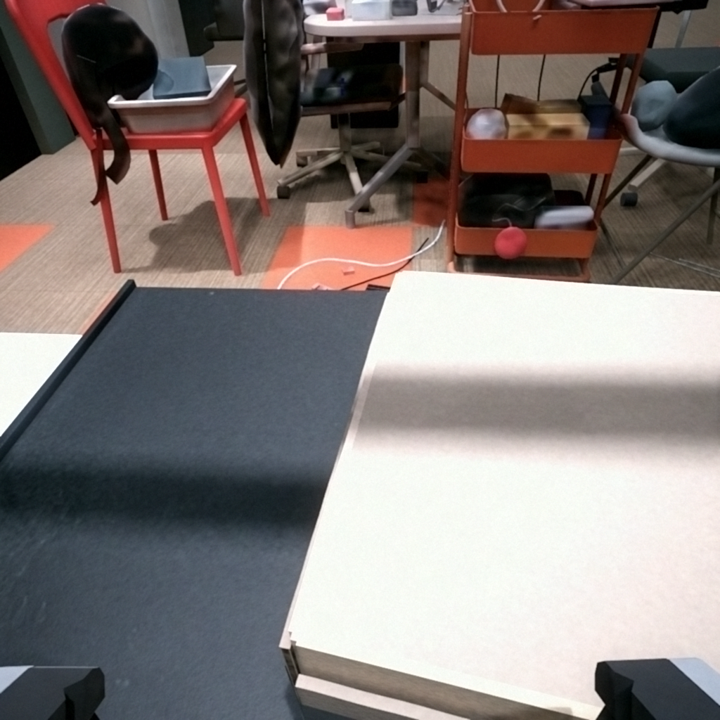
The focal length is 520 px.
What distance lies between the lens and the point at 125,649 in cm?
22.7

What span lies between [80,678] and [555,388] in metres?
0.172

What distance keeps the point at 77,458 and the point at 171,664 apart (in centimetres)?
14.4

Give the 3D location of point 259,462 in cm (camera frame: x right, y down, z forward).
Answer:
(-5.8, 5.9, 30.3)

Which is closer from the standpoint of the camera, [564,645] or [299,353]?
[564,645]

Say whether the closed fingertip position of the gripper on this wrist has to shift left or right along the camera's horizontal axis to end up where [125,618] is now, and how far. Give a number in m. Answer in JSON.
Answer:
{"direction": "left", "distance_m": 0.105}

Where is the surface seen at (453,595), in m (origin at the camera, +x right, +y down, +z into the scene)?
(0.025, 0.062, 0.139)

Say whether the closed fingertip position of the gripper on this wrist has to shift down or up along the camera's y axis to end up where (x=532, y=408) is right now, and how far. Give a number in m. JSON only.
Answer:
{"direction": "up", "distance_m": 0.036}

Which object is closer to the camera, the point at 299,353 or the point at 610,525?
the point at 610,525

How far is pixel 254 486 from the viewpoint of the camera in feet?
0.953

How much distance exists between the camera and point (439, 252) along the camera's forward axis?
1896 millimetres

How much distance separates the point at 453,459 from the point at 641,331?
0.112 meters

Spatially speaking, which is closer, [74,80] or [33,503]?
[33,503]

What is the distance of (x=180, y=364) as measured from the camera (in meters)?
0.374

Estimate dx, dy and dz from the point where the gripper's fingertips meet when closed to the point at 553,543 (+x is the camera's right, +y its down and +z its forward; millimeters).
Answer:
(56, -1, 67)

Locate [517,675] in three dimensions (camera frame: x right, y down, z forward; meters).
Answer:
(0.037, 0.074, 0.123)

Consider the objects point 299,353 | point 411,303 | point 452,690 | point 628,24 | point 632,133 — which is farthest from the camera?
point 632,133

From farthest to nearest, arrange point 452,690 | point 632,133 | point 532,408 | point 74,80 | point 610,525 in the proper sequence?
point 74,80
point 632,133
point 532,408
point 610,525
point 452,690

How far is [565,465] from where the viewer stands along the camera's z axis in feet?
0.560

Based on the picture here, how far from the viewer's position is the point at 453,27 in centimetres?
153.2

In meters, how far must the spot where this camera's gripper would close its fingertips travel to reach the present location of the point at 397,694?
0.064

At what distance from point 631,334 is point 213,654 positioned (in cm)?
22.4

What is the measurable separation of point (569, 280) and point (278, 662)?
1.565 meters

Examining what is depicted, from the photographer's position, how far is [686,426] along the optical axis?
0.181m

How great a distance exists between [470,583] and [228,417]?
8.78 inches

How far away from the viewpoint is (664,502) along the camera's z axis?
0.518 feet

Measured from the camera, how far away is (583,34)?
1199 mm
